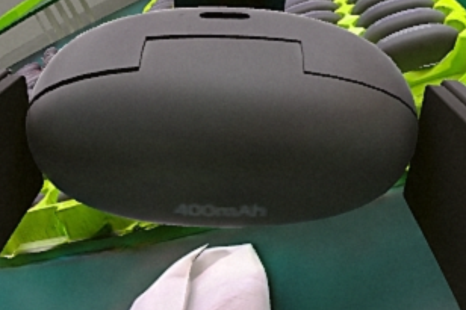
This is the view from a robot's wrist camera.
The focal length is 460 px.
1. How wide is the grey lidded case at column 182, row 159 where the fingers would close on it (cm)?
3.0 centimetres
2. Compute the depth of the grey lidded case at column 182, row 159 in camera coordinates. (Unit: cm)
6.2 centimetres
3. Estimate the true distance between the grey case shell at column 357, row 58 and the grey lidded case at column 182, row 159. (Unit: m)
0.034 metres
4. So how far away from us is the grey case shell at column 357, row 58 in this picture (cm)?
7.3 centimetres
